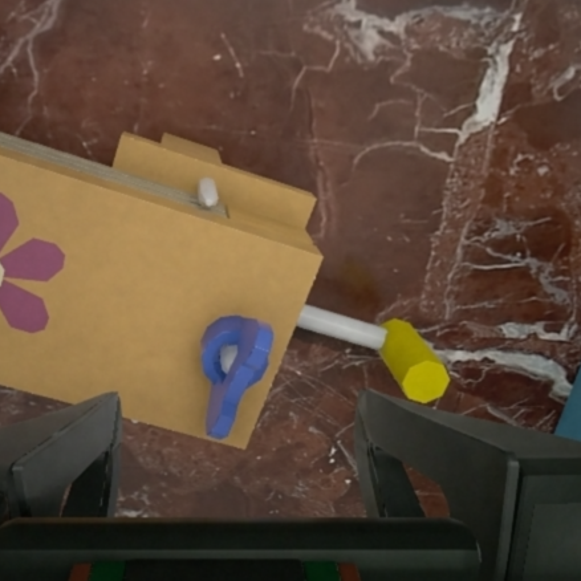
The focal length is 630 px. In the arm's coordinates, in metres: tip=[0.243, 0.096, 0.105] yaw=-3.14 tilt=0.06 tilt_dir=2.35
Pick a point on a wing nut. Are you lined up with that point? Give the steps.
Wing nut: at (260, 340)
Spot straight below the gripper: (227, 337)
Gap right in the image ≈ 0.008 m
Gap up in the image ≈ 0.007 m
Image right, in the arm's axes = (cos(yaw), sin(yaw)) = (cos(-3.14), sin(-3.14)) = (-1.000, -0.002)
Image up, in the arm's axes = (-sin(yaw), cos(yaw)) = (0.002, -1.000)
Move = gap right × image right + gap up × image up = 0.008 × (-1.000, -0.002) + 0.007 × (0.002, -1.000) = (-0.008, -0.007) m
Goal = tip + move = (0.243, 0.096) + (-0.008, -0.007) = (0.235, 0.089) m
Length of the move = √((-0.008)² + (-0.007)²) = 0.011 m
Lined up (within 0.02 m)? 0.011 < 0.02, so yes
